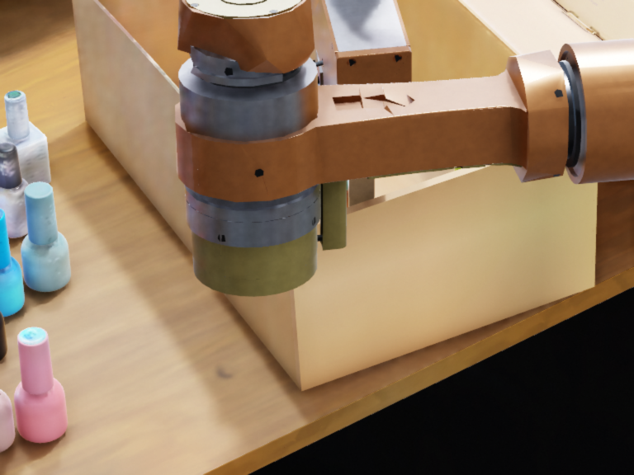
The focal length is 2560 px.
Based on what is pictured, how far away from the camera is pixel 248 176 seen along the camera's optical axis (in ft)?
3.784

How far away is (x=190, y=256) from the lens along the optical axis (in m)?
1.731

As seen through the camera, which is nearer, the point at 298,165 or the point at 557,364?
the point at 298,165

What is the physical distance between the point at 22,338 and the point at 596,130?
500mm

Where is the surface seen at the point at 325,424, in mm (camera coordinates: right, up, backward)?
(5, -117, -1604)

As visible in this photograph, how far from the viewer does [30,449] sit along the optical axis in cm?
158.1

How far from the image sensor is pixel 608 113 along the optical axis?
1.168 meters

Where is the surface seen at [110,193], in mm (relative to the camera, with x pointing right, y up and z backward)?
(-145, 31, -1790)

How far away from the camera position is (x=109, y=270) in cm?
172.0

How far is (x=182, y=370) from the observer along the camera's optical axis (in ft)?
5.371

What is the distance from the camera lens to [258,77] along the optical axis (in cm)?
113.9

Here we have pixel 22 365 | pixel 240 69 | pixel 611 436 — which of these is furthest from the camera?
pixel 611 436

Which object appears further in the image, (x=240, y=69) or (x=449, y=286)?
(x=449, y=286)

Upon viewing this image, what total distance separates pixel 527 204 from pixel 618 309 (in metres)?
0.370

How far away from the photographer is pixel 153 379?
1.630m

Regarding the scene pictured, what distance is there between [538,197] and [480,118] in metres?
0.457

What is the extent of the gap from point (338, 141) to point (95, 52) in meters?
0.653
